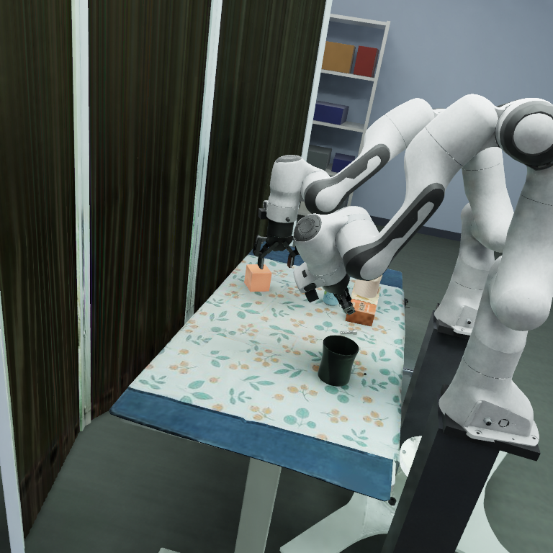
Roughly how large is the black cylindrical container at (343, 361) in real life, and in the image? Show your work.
Physical size: about 12.8 cm
Edges: (328, 384), (344, 336)
Size in pixels = sqrt((344 - 328)^2 + (384 - 336)^2) = 51 px
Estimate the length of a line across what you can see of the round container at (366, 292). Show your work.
Physical size: about 7.6 cm
Edges: (354, 288), (377, 289)
Size in pixels = sqrt((377 - 354)^2 + (289 - 288)^2) = 23 px
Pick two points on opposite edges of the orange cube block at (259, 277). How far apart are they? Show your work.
Physical size: about 9.4 cm
Edges: (244, 277), (271, 277)
Size in pixels = 271 - 244 = 27 px
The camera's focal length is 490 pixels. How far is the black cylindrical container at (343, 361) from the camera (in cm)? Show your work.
Distance = focal length * physical size / size in pixels = 490 * 12.8 / 51 = 123.0 cm
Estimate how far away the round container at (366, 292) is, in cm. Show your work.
Distance = focal length * physical size / size in pixels = 490 * 7.6 / 23 = 161.9 cm
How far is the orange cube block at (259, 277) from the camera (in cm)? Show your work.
Distance = focal length * physical size / size in pixels = 490 * 9.4 / 27 = 170.6 cm
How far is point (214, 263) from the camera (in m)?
2.18
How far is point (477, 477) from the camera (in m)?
1.15
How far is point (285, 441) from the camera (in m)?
1.02
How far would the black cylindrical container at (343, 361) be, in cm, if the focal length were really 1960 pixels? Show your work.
Distance = focal length * physical size / size in pixels = 1960 * 12.8 / 51 = 491.9 cm
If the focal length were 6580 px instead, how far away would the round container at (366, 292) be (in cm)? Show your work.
Distance = focal length * physical size / size in pixels = 6580 * 7.6 / 23 = 2174.3 cm
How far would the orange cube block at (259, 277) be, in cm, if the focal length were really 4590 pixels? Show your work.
Distance = focal length * physical size / size in pixels = 4590 * 9.4 / 27 = 1598.0 cm
